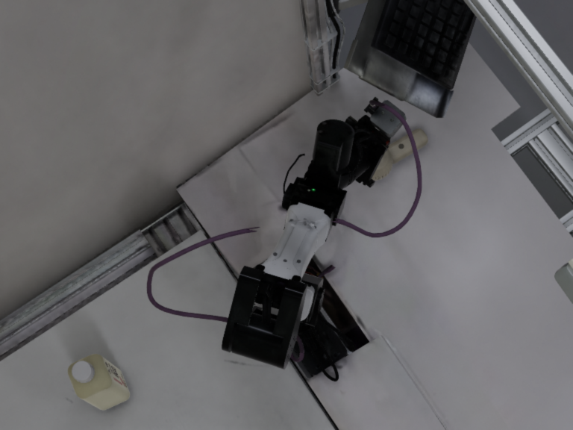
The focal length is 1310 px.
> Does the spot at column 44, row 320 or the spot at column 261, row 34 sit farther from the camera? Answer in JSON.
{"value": "spot at column 44, row 320"}
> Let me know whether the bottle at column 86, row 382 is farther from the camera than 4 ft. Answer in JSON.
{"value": true}
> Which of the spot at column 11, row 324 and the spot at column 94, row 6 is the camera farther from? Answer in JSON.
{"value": "spot at column 11, row 324"}
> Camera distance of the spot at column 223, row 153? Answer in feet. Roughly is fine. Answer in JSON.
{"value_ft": 7}
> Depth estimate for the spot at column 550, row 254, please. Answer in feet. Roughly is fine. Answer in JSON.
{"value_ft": 7}
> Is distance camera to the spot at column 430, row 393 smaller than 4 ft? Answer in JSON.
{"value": false}
